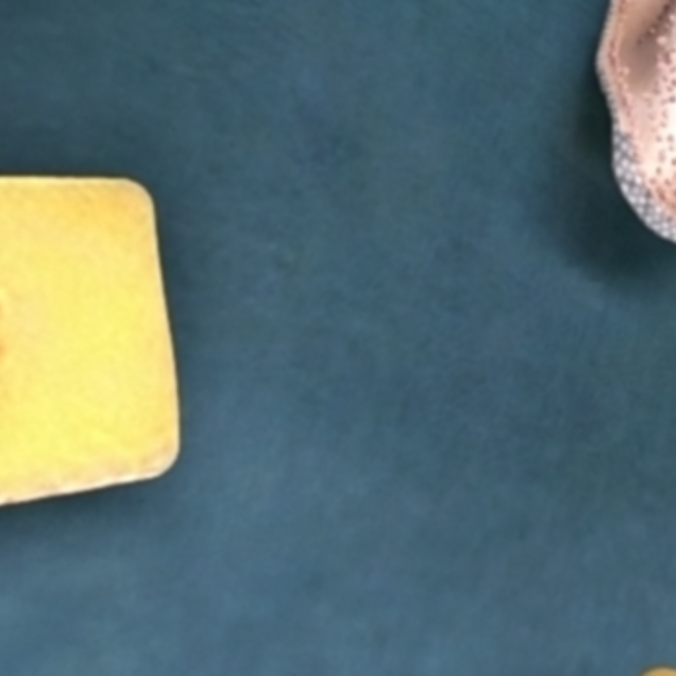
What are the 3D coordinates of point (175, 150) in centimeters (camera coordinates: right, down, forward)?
(-4.6, -5.3, 21.6)

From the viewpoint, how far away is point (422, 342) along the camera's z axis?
244mm

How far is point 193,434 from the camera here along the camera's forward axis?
0.208m

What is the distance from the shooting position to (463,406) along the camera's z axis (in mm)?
248

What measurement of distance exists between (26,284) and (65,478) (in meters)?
0.043

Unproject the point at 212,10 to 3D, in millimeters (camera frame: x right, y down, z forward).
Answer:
(-37, -97, 227)

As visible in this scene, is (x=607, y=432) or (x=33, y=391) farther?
(x=607, y=432)

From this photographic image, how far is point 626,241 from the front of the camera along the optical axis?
0.957 ft

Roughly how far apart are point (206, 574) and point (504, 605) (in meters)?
0.105

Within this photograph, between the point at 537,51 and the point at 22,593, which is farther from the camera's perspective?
the point at 537,51

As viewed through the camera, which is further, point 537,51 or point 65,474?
point 537,51

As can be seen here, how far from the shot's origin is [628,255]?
291 millimetres

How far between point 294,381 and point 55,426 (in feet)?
0.252

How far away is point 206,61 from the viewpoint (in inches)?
8.81

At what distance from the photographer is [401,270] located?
244mm

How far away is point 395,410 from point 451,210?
0.074 m

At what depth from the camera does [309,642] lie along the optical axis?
214 mm
